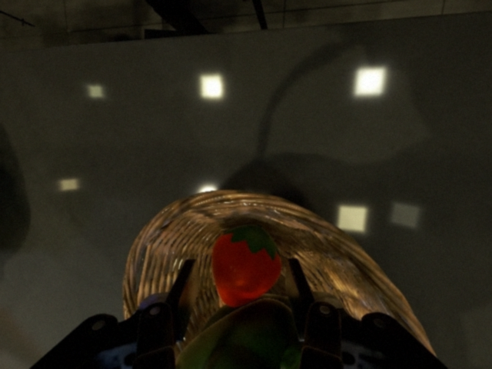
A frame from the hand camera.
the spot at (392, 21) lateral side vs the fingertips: Right.
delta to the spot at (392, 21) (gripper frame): Right by 9 cm, up by 15 cm and forward by 2 cm.
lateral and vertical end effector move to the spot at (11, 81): Left by 21 cm and up by 13 cm.
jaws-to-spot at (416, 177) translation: Right by 11 cm, up by 6 cm and forward by 1 cm.
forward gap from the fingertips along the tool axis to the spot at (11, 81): 8 cm.
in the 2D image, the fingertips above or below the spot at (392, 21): Below.
